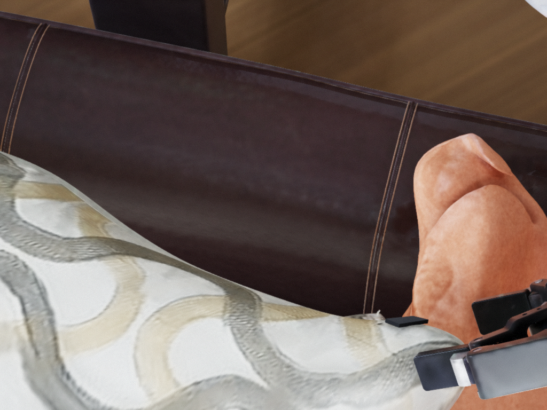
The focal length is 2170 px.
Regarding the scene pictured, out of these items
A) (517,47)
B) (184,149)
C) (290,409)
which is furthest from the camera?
(517,47)

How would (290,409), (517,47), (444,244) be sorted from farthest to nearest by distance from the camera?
(517,47) > (444,244) > (290,409)

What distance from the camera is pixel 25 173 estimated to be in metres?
1.390

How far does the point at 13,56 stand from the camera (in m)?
1.535

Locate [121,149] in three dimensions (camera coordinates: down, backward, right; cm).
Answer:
(-3.9, -151.9, -10.6)

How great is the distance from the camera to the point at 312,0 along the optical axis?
88.84 inches

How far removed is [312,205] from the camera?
1.511 meters

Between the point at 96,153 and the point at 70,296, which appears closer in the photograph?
the point at 70,296

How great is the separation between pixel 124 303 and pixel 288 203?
23.8 centimetres

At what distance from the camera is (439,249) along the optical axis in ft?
4.484

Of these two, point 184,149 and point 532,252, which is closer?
point 532,252

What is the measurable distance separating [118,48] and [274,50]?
70.9 cm

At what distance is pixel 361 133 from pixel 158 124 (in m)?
0.142

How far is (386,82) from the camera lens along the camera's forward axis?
2.232m

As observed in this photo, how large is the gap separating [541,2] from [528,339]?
310 mm

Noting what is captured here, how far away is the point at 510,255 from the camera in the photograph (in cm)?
136.8

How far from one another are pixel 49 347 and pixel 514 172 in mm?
382

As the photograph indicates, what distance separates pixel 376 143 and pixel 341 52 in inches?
29.08

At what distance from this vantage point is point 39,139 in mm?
1522

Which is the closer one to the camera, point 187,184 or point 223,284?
point 223,284

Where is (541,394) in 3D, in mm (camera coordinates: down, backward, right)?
(118, -1353, 167)

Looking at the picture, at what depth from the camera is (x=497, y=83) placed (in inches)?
87.83

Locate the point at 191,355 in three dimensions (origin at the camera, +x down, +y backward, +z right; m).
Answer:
(0.089, -1.283, -0.048)
